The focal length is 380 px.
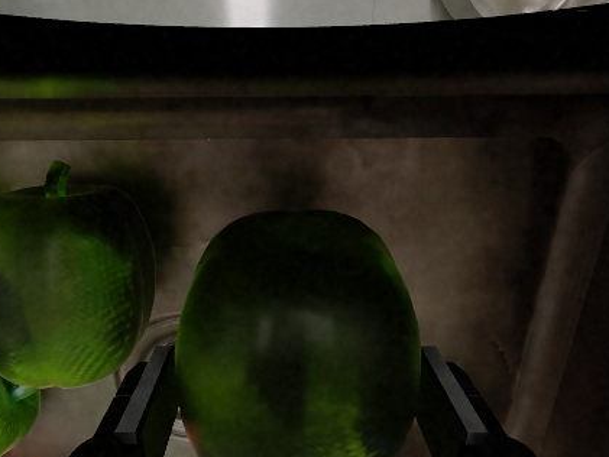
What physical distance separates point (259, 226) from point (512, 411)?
0.267 metres

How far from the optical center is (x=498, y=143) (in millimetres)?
222

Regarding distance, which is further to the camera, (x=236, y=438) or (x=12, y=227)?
(x=12, y=227)

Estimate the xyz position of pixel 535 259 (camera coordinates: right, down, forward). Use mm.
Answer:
(143, 20, 247)

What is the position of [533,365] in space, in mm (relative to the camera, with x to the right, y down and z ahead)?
(156, 94, 271)

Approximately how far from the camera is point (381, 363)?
0.096 m

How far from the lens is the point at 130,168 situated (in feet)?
0.697

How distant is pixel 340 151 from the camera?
0.712 ft

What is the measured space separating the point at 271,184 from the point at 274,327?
139 millimetres

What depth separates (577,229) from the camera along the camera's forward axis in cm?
23.5

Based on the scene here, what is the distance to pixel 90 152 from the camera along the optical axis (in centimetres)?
20.8

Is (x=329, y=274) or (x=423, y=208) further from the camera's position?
(x=423, y=208)

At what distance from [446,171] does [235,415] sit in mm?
182

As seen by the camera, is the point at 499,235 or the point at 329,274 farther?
the point at 499,235

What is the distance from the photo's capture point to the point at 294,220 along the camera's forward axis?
13.0cm

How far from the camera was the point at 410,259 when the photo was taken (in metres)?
0.246

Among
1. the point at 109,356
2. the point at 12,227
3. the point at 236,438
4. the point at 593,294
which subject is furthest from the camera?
the point at 593,294

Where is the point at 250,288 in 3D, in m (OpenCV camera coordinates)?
(-0.014, 0.015, 0.096)

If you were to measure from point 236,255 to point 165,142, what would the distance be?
0.423 ft

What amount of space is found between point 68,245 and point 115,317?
39mm

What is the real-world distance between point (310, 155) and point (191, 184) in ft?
0.233

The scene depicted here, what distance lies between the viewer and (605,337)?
0.220 meters

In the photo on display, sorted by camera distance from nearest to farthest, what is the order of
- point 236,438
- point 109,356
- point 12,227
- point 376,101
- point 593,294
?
point 236,438 → point 12,227 → point 109,356 → point 376,101 → point 593,294
